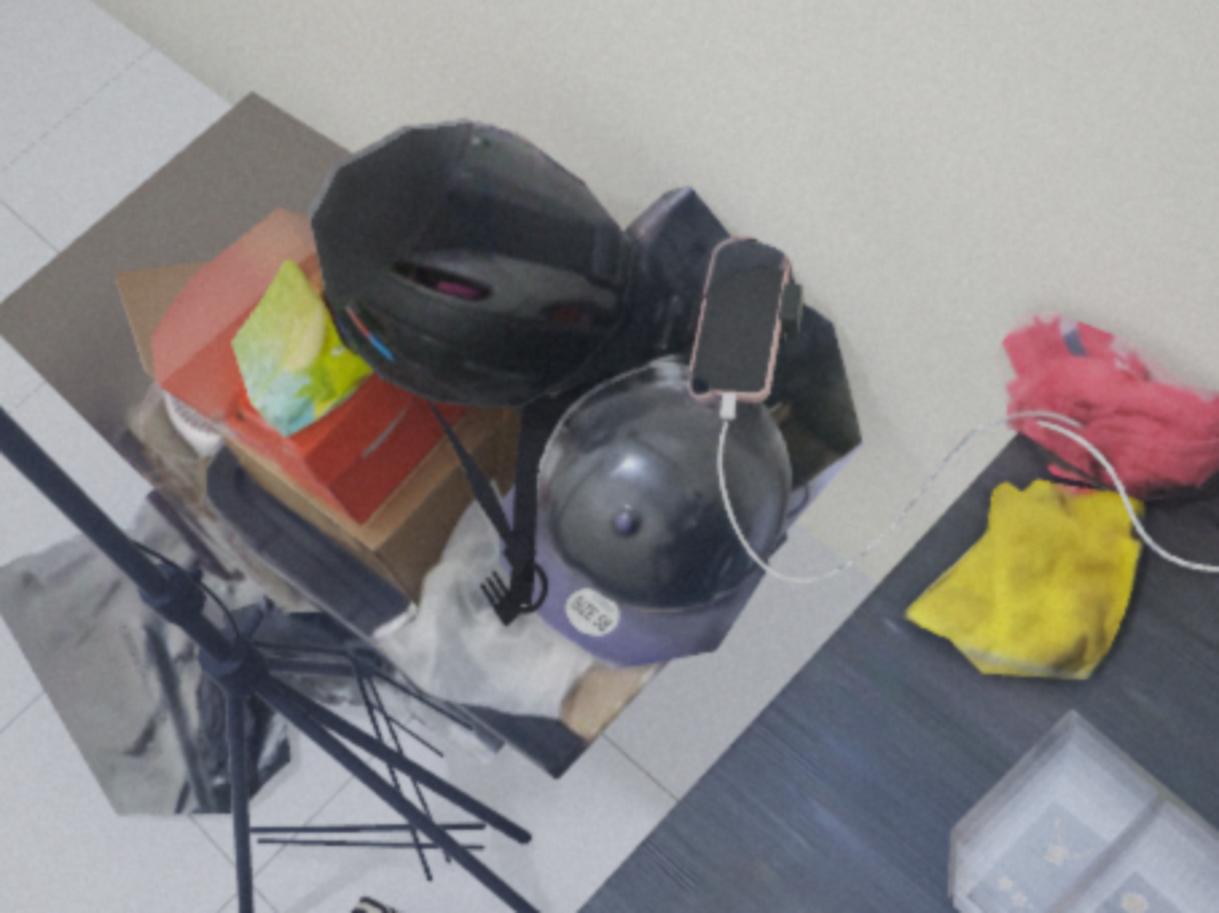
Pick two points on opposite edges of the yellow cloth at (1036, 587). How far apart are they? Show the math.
Actual span: about 14.8 cm
Opposite edges: (980, 669), (1103, 491)
Span in the image = sqrt((1103 - 980)^2 + (669 - 491)^2) = 216 px
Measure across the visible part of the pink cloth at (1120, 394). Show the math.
Actual span: about 9.5 cm
Opposite edges: (1087, 480), (1139, 346)
Span in the image = sqrt((1139 - 1087)^2 + (480 - 346)^2) = 144 px
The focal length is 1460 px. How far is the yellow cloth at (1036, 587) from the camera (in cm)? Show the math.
Distance = focal length * actual span / span in the image = 1460 * 14.8 / 216 = 100.0 cm
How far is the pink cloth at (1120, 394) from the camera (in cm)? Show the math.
Distance = focal length * actual span / span in the image = 1460 * 9.5 / 144 = 96.3 cm
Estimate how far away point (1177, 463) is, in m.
0.950
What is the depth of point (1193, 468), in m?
0.951
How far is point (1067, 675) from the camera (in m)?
0.922
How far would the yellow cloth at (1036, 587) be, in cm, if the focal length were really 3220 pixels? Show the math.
Distance = focal length * actual span / span in the image = 3220 * 14.8 / 216 = 220.6 cm
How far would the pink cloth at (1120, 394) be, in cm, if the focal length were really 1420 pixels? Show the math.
Distance = focal length * actual span / span in the image = 1420 * 9.5 / 144 = 93.7 cm
